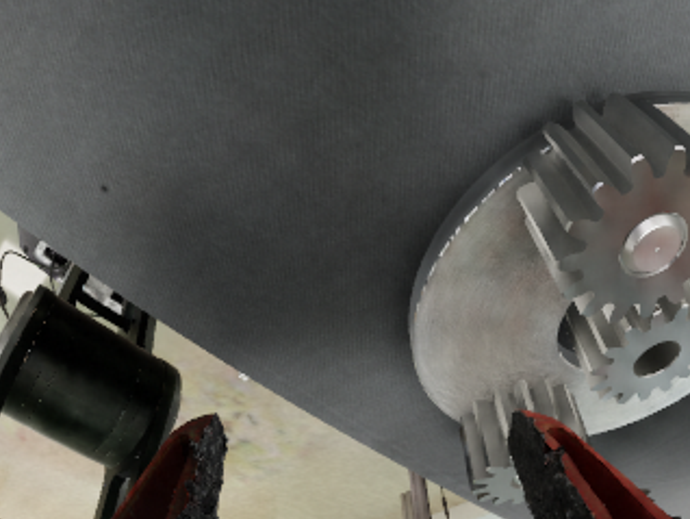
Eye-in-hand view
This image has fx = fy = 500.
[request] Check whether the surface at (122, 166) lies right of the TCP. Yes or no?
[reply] No.
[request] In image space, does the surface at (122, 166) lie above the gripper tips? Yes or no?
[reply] Yes.
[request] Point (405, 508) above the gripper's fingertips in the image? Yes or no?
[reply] No.
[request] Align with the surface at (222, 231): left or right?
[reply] Left.
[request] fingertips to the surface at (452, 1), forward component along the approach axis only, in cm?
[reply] 1.3 cm.
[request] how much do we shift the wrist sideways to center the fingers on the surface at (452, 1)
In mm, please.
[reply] Right: 15 mm.
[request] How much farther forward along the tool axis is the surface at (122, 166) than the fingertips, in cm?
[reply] 2.6 cm.
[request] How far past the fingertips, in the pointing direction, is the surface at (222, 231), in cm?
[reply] 3.4 cm.
